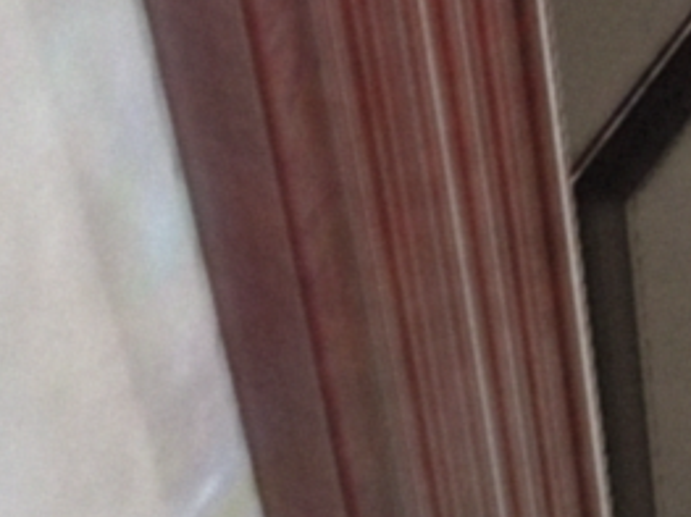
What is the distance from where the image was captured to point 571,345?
1.188 m

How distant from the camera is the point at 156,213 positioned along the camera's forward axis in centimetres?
105.1

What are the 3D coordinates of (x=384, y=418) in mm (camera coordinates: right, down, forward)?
(7, 28, 1115)

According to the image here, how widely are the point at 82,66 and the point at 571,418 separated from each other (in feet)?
0.783

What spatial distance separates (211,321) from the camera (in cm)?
109.6

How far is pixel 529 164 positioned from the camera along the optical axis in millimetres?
1121

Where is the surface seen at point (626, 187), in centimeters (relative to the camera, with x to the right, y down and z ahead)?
(7.0, -1.8, 159.4)

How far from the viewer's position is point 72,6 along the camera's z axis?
98.2 centimetres

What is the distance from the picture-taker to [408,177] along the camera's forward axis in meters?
1.065

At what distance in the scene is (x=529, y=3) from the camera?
1.078 meters

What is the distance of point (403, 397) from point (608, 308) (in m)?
0.516

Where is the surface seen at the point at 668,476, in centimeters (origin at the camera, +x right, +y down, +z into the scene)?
(8.7, 5.9, 174.1)

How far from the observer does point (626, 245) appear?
5.296ft

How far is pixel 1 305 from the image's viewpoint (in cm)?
101.6
